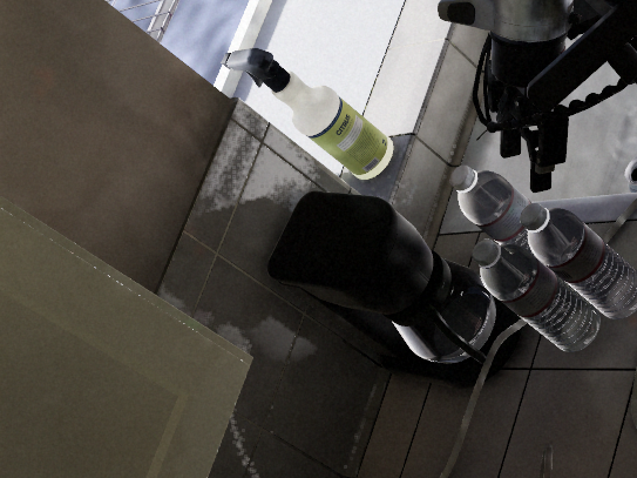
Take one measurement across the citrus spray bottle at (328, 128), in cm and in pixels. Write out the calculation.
True size ≈ 6.7 cm
Edge pixels: (315, 144), (348, 104)
Size in the image = √((348 - 315)² + (144 - 104)²) = 52 px
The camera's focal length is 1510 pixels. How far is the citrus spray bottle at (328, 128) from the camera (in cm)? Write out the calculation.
Distance = focal length × true size / size in the image = 1510 × 6.7 / 52 = 194.6 cm
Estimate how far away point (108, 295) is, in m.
1.255
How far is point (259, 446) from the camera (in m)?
1.793
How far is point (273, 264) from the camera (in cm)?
178.5
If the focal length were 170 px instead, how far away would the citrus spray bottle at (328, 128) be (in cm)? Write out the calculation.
Distance = focal length × true size / size in the image = 170 × 6.7 / 52 = 21.9 cm
